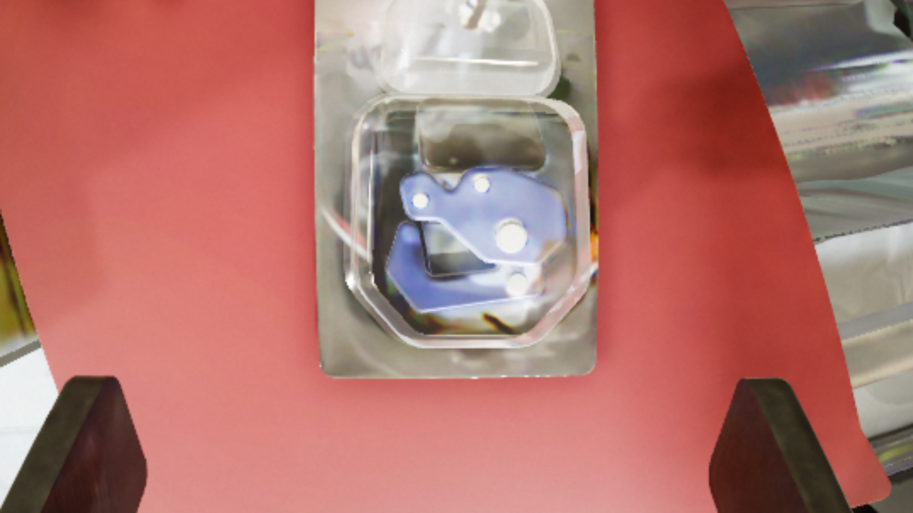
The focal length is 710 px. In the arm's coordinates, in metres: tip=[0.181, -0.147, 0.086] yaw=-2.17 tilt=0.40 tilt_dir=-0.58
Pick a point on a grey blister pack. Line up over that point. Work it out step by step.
Grey blister pack: at (437, 62)
Going straight down, the gripper lands at: (430, 305)
Error right in the picture ≈ 0.001 m
Error up in the picture ≈ 0.057 m
Picture right, in the arm's axes = (cos(yaw), sin(yaw)) = (cos(-2.17), sin(-2.17)) = (-0.564, -0.826)
Picture up, in the arm's axes = (-sin(yaw), cos(yaw)) = (0.826, -0.564)
Move = error right · picture right + error up · picture up = 0.001 · (-0.564, -0.826) + 0.057 · (0.826, -0.564) = (0.047, -0.033) m
Goal = tip + move = (0.181, -0.147) + (0.047, -0.033) = (0.228, -0.180) m
Distance to move = √(0.047² + (-0.033)²) = 0.057 m
Lined up before moving (within 0.02 m)? 0.057 ≥ 0.02, so no
